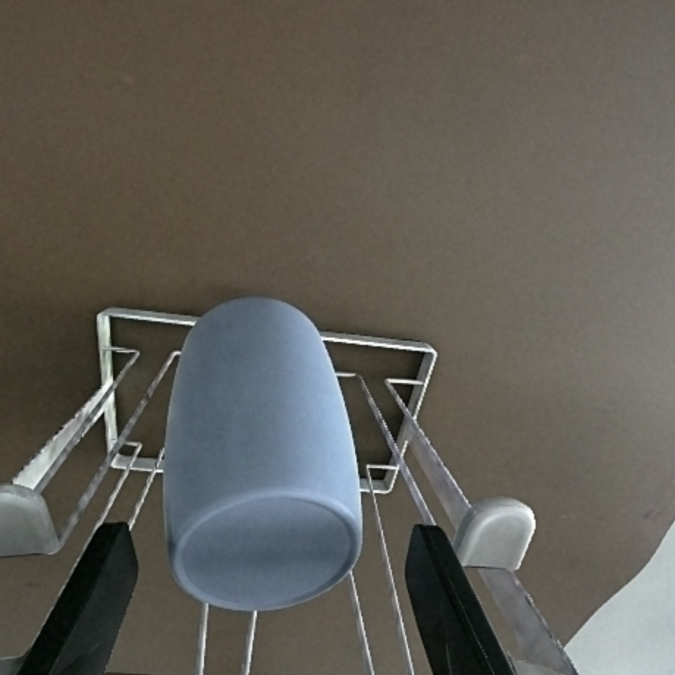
How far away from the viewer does the surface at (571, 184) sit? [centimetres] Answer: 23.6cm
Depth reading at the surface at (165, 128)? [centimetres] Answer: 17.2cm
What depth does the camera see the blue cup at pixel (251, 528) at? [centimetres] Answer: 8.0cm
Checking: how far is the surface at (126, 574) from my camera right now? [centimetres] Answer: 7.3cm
Determine whether the surface at (451, 531) or the surface at (637, 263) is closer to the camera. Answer: the surface at (637, 263)
